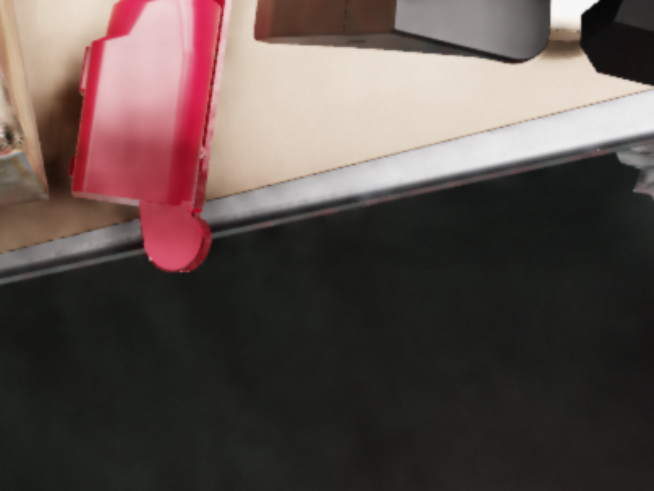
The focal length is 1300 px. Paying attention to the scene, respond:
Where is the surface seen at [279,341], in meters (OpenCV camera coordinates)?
(-0.042, 0.084, 1.149)

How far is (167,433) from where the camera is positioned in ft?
3.709

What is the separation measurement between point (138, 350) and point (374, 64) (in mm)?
801

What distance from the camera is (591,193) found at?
1.196m

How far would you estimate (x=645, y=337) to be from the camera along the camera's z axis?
118.9 cm

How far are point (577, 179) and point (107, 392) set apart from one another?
465 mm

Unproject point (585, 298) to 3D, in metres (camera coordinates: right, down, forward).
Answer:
(0.236, 0.049, 1.186)

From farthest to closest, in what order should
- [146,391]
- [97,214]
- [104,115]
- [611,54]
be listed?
[146,391], [97,214], [104,115], [611,54]

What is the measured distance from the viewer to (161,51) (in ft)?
1.092

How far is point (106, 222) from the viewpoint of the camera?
0.353 meters

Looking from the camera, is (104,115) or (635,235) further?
(635,235)

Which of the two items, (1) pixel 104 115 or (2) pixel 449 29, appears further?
(1) pixel 104 115

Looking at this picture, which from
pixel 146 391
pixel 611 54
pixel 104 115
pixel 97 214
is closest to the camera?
pixel 611 54

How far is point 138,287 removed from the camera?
3.737ft

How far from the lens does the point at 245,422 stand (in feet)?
3.737

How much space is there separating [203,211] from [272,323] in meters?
0.794

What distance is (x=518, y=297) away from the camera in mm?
1179

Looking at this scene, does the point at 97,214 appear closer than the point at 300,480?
Yes

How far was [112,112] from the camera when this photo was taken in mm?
330

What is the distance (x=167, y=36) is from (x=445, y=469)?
0.873 meters

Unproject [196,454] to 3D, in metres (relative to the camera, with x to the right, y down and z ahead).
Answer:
(-0.113, 0.181, 1.132)

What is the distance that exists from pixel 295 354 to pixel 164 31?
2.724 feet

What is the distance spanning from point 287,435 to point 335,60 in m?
0.808
